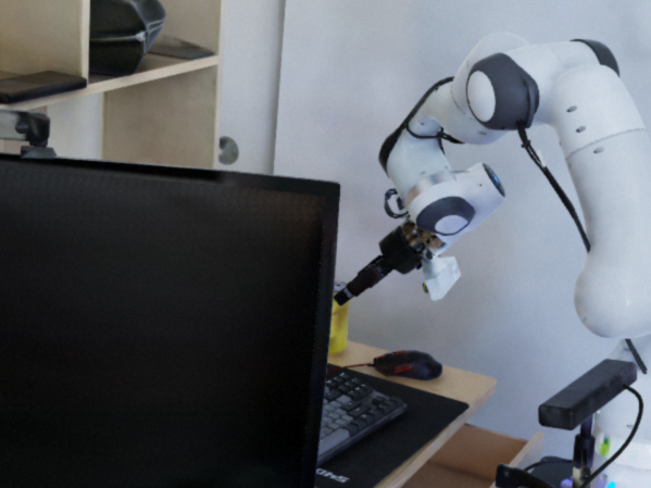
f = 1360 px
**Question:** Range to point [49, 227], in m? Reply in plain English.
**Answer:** Its depth is about 1.48 m.

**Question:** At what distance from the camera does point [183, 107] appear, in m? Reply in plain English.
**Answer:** Around 2.49 m.

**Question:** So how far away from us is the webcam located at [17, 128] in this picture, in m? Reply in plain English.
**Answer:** It's roughly 1.45 m from the lens.

